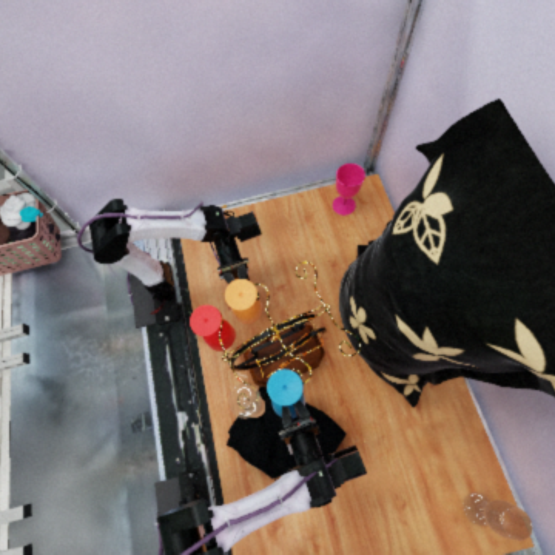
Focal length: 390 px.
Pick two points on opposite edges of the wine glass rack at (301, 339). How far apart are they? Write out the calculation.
Actual size ≈ 27.1 cm
Edge pixels: (228, 362), (329, 305)
Size in the image = √((329 − 228)² + (362 − 305)²) = 116 px
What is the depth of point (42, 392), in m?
1.144
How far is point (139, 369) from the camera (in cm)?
114.8
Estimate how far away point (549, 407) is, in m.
0.789
